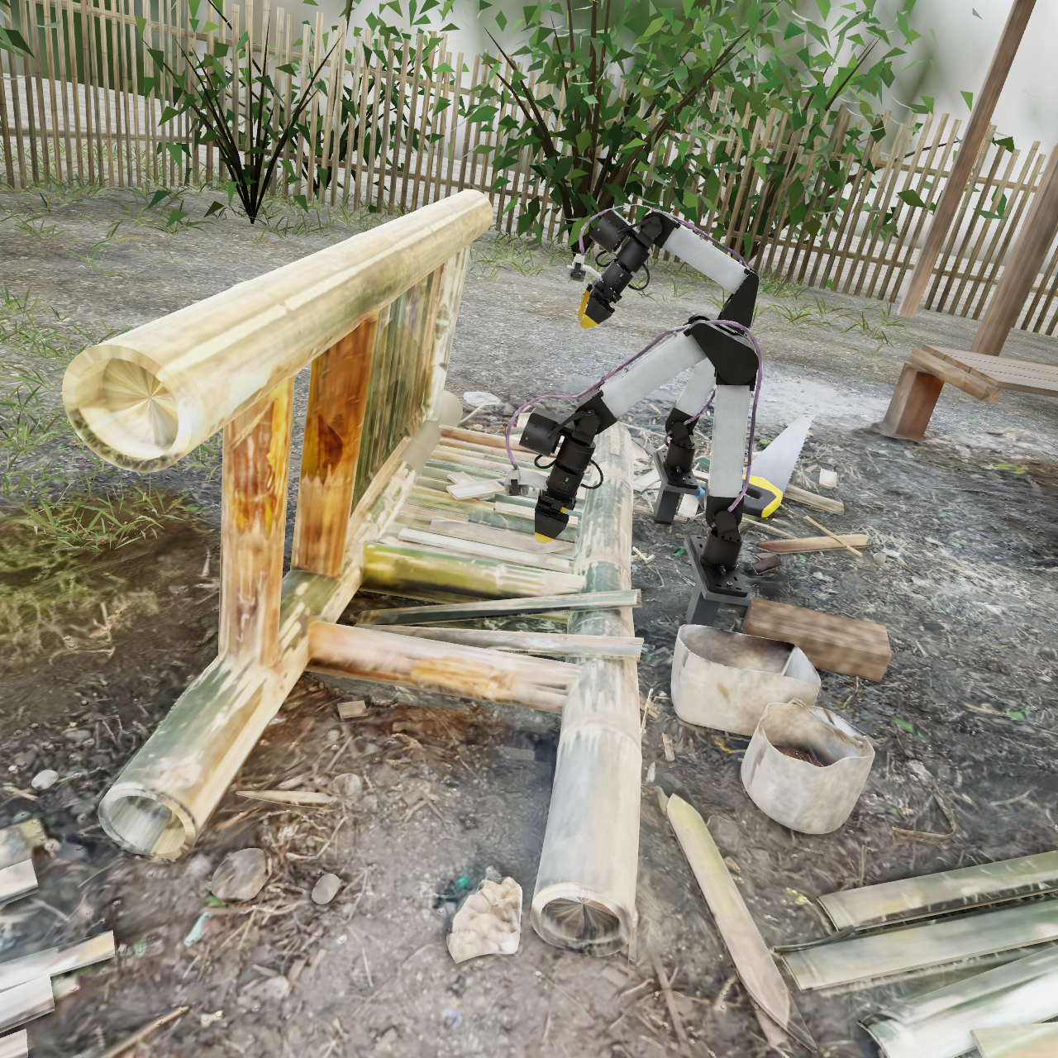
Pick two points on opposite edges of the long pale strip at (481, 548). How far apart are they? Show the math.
Physical span ≈ 31.8 cm
Opposite edges: (400, 533), (568, 566)
Span in pixels = sqrt((568 - 400)^2 + (566 - 533)^2) = 171 px
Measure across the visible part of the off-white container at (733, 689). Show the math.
Physical span ≈ 22.1 cm
Opposite edges: (672, 670), (816, 698)
Span in pixels = sqrt((816 - 672)^2 + (698 - 670)^2) = 147 px
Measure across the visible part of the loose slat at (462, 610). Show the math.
Physical span ≈ 48.4 cm
Opposite edges: (357, 619), (641, 597)
Span in pixels = sqrt((641 - 357)^2 + (619 - 597)^2) = 285 px
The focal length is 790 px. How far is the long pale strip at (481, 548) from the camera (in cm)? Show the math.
Distance = focal length * physical span / span in pixels = 790 * 31.8 / 171 = 146.9 cm
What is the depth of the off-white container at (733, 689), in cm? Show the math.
Distance = focal length * physical span / span in pixels = 790 * 22.1 / 147 = 118.8 cm
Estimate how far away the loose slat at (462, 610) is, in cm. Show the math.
Distance = focal length * physical span / span in pixels = 790 * 48.4 / 285 = 134.2 cm
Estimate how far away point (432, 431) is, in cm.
191.8
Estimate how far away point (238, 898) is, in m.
0.865
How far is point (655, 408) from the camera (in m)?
2.602
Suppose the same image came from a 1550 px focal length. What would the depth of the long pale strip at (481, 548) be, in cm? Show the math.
Distance = focal length * physical span / span in pixels = 1550 * 31.8 / 171 = 288.2 cm
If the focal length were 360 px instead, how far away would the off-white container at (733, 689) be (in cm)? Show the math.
Distance = focal length * physical span / span in pixels = 360 * 22.1 / 147 = 54.1 cm
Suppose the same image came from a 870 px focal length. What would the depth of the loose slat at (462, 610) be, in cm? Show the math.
Distance = focal length * physical span / span in pixels = 870 * 48.4 / 285 = 147.7 cm
